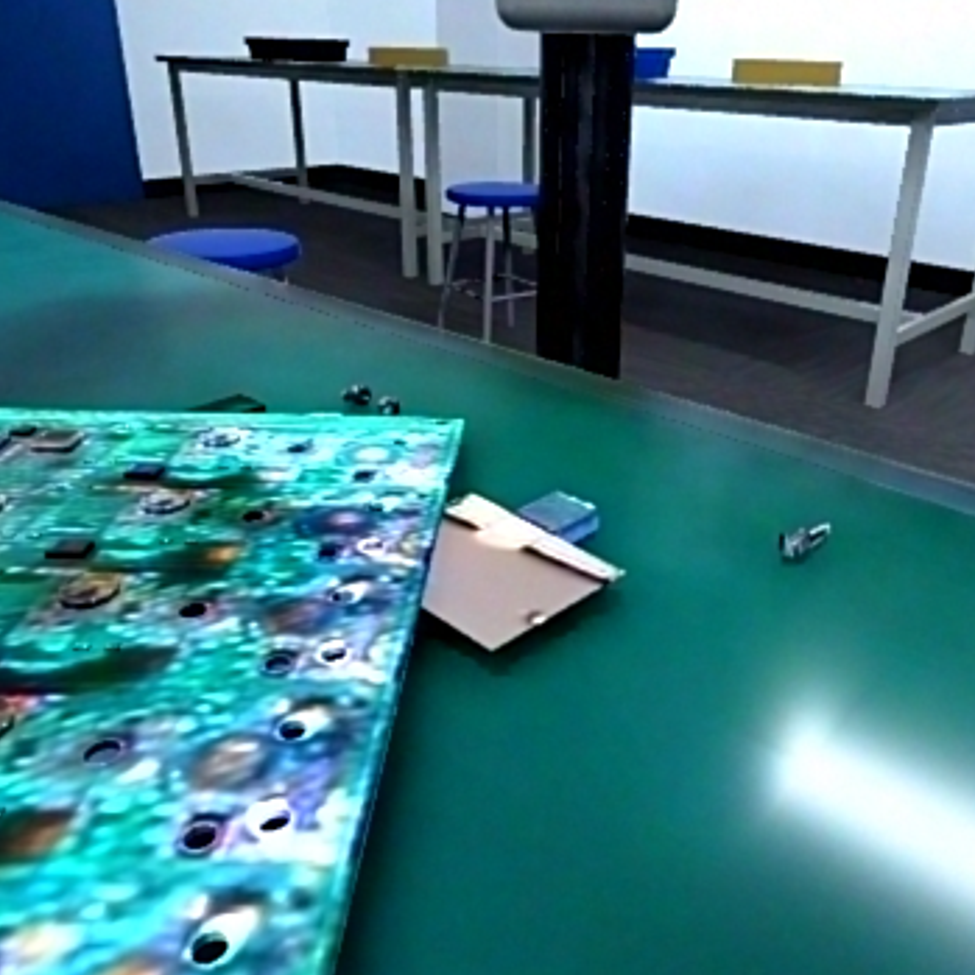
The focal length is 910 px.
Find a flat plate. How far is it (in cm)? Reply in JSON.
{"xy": [479, 557], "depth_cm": 14.3}
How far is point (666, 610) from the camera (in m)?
0.139
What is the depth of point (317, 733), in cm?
10.4
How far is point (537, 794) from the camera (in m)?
0.104
